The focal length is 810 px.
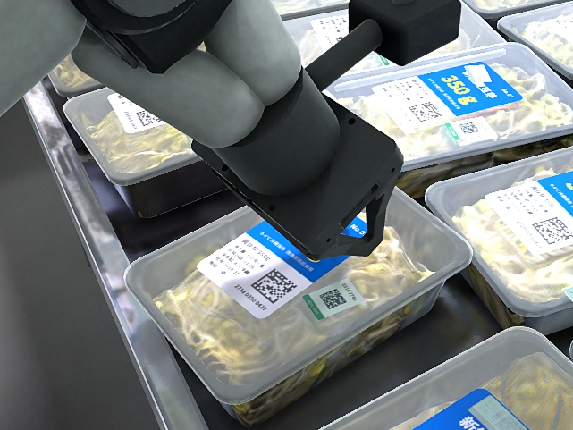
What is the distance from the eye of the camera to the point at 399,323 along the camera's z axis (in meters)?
0.49

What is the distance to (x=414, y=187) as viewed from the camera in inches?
23.03

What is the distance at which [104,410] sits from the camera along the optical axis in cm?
142.5

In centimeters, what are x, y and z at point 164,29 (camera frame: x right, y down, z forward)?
(-4.9, -7.4, 32.1)

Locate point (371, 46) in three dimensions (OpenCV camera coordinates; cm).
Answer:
(4.1, -8.2, 39.3)

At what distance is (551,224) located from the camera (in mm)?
499

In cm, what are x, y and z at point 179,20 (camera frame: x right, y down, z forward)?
(-4.3, -7.8, 32.3)

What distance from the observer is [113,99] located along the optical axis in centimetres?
61.9

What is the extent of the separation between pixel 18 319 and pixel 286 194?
133.8 centimetres

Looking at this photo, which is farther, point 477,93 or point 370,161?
point 477,93

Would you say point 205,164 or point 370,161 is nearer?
point 370,161

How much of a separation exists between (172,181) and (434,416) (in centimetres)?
26.8

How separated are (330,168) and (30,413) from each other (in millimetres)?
1206

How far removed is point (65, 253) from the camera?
1.73 meters

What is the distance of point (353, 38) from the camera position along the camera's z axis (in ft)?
1.28

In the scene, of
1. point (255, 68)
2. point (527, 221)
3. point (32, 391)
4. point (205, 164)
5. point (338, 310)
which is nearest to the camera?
point (255, 68)

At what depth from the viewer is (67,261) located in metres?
1.72

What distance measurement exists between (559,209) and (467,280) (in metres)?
0.07

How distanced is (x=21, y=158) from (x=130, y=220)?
4.947 ft

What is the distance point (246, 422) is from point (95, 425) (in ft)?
3.40

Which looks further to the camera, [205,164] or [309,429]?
[205,164]

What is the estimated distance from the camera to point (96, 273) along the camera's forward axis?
0.58m

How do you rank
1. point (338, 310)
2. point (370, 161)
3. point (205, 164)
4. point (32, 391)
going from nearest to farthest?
point (370, 161) < point (338, 310) < point (205, 164) < point (32, 391)
